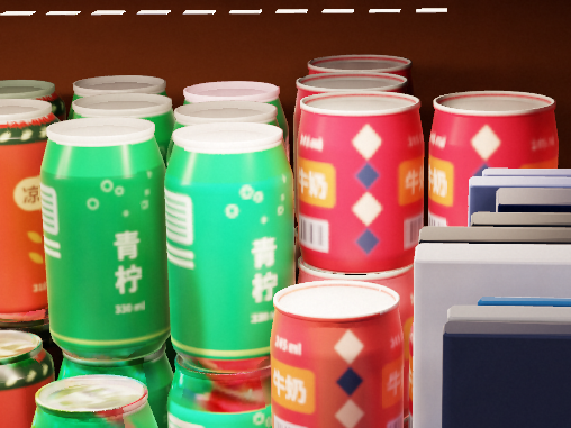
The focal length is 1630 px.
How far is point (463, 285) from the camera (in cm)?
54.4
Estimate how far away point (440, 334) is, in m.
0.55
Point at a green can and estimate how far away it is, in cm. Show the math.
Location: (224, 179)
Edge pixels: (226, 122), (236, 372)
Apparent size = √((236 - 226)² + (372 - 122)²) = 250 px
Physical size ≈ 13.2 cm
Distance = focal length · physical size / apparent size = 1630 · 13.2 / 250 = 86.1 cm
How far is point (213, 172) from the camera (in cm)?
80.6
